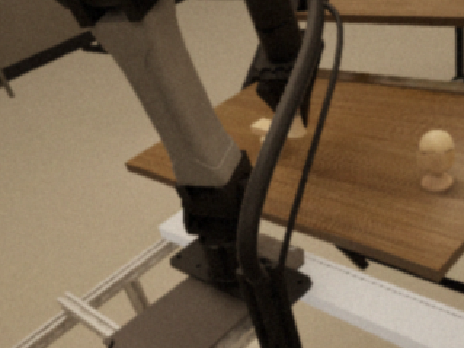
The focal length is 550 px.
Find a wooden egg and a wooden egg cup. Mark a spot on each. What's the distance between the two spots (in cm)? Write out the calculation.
Wooden egg: at (440, 140), depth ≈ 69.0 cm
Wooden egg cup: at (437, 182), depth ≈ 72.9 cm
Gap in the image plane ≈ 4.9 cm
Depth gap = 72.9 − 69.0 = 3.9 cm
Total distance = √(gap in the image plane² + depth gap²) = √(4.9² + 3.9²) = 6.3 cm
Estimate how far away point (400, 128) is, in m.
0.889
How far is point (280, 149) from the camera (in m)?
0.318
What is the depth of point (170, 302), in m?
0.681
